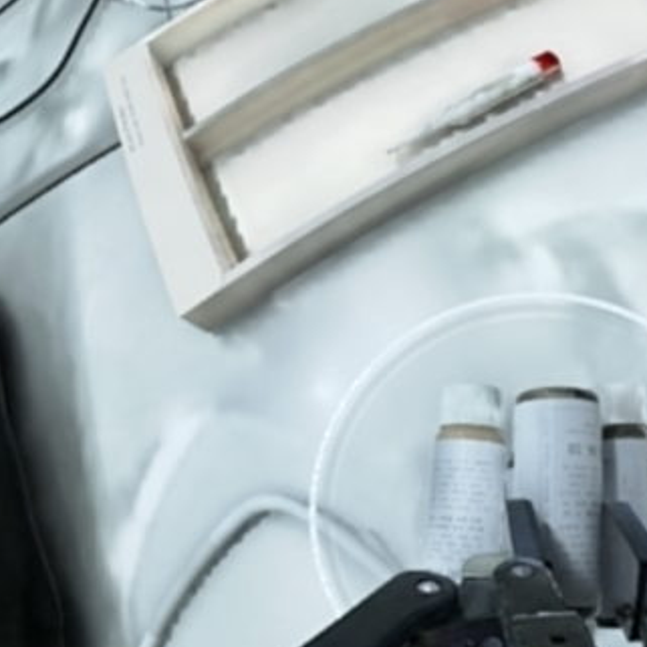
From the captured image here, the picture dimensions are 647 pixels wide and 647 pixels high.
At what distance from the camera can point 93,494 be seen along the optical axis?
0.289 m

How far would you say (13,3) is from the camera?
488mm

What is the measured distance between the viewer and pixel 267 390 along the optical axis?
0.272 m

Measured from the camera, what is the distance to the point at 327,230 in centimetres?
26.3

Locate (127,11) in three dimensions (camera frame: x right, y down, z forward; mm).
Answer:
(-152, -225, 416)

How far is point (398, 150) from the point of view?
0.280 m

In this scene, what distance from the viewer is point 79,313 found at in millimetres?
327

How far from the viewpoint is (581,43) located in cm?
27.9

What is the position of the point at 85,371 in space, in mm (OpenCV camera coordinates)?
(-123, 21, 313)

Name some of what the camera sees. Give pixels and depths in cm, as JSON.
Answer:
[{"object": "divided tray", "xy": [188, 101], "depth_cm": 35.0}]

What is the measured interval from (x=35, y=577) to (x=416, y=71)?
30.0cm

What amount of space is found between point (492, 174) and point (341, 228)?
0.071m

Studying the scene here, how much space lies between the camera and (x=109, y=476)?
288mm

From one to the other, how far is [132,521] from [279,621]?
85 millimetres
